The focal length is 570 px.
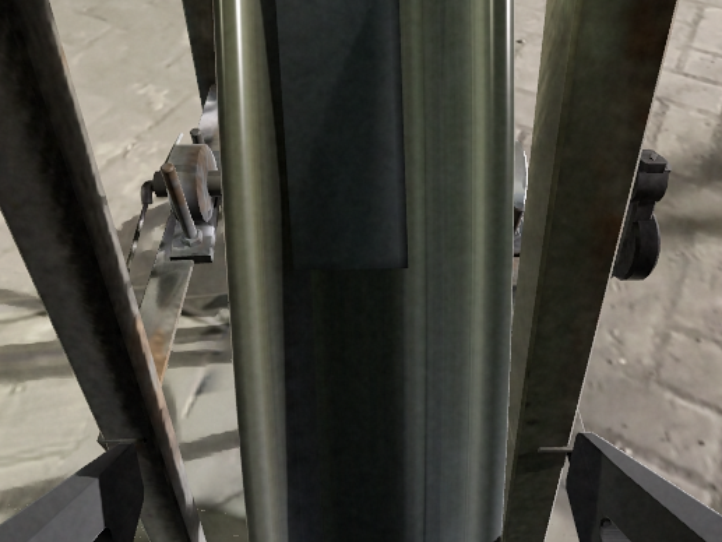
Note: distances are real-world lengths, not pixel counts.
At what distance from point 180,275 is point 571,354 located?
0.23 meters

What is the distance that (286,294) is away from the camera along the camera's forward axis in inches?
3.48

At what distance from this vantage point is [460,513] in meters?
0.10

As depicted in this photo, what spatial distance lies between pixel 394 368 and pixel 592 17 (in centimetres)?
11.2

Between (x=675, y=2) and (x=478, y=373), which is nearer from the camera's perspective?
(x=478, y=373)

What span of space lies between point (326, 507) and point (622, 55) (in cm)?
13.6

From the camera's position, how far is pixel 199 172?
0.35 m

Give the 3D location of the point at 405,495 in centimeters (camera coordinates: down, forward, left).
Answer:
(3.8, 9.8, -0.8)

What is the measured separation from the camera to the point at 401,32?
0.08 meters

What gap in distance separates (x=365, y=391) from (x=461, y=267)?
25mm

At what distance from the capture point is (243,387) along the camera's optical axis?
0.270 feet

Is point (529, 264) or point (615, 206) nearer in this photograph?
point (615, 206)

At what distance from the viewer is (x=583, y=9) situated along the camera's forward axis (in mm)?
146

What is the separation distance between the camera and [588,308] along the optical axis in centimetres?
21.9

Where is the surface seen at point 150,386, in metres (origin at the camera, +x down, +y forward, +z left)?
(0.057, 0.282, 0.104)

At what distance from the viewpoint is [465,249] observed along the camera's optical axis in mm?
84

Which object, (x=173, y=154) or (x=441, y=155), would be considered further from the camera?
(x=173, y=154)
